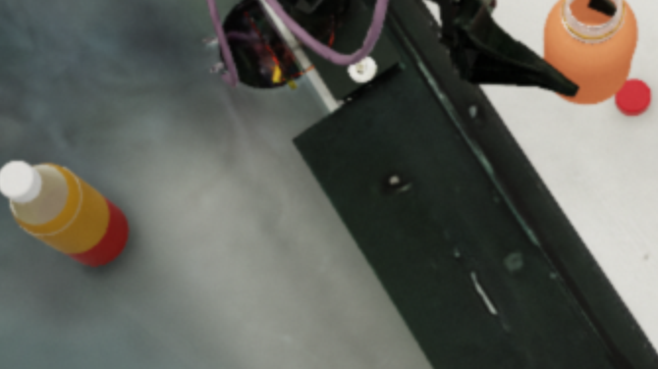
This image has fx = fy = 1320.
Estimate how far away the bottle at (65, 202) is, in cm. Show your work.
True size ≈ 6.2 cm
Edges: (41, 240), (82, 178)
Size in the image = √((82 - 41)² + (240 - 178)²) = 74 px
Depth = focal length × true size / size in the image = 1320 × 6.2 / 74 = 110.6 cm
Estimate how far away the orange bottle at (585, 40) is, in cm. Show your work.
True size ≈ 6.1 cm
Edges: (544, 38), (636, 44)
Size in the image = √((636 - 544)² + (44 - 38)²) = 92 px
Depth = focal length × true size / size in the image = 1320 × 6.1 / 92 = 87.5 cm
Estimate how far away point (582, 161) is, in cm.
115.4
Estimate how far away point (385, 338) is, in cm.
114.7
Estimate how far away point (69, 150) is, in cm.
124.5
